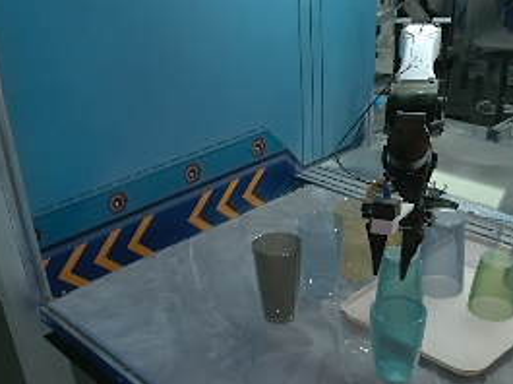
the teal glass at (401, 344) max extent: 0.129 meters
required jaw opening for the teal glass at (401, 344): 0.074 meters
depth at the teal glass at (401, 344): 0.964 meters
